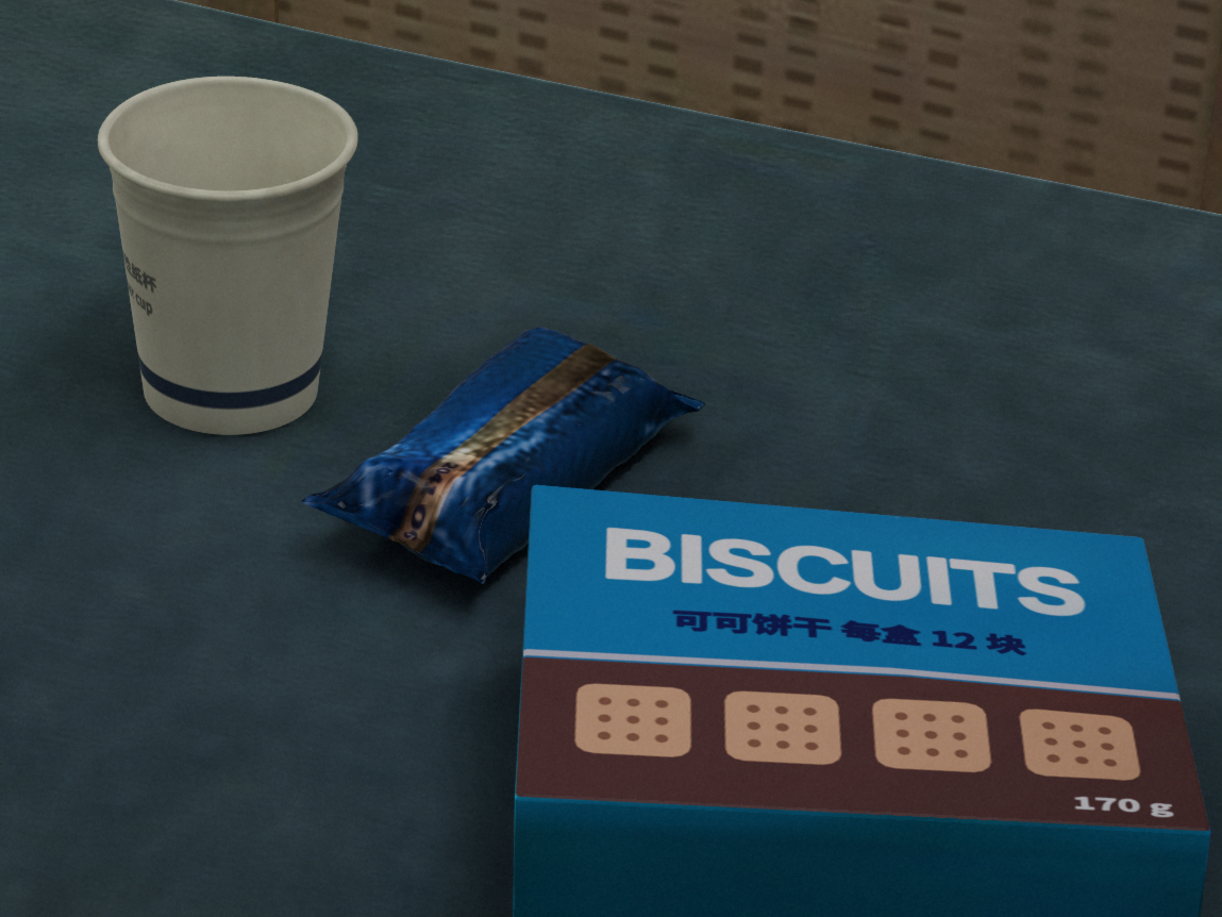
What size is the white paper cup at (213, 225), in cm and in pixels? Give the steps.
Real size ≈ 10.4 cm
Edge pixels: (181, 427), (237, 76)
Apparent size = √((237 - 181)² + (427 - 76)²) = 355 px
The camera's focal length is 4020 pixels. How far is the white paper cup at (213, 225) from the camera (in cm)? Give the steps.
Depth = focal length · real size / apparent size = 4020 · 10.4 / 355 = 117.8 cm
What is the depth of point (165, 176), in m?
1.174
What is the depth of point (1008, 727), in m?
0.969
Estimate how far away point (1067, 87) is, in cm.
166.8
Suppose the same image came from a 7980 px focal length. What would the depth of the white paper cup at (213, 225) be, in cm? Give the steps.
Depth = focal length · real size / apparent size = 7980 · 10.4 / 355 = 233.8 cm
